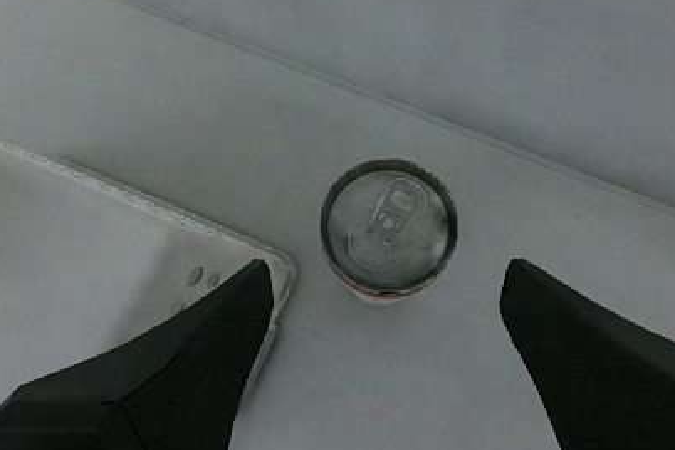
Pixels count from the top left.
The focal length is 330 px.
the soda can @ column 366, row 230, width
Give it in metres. Approximately 0.057 metres
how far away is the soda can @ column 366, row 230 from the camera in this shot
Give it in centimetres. Approximately 12.9 centimetres
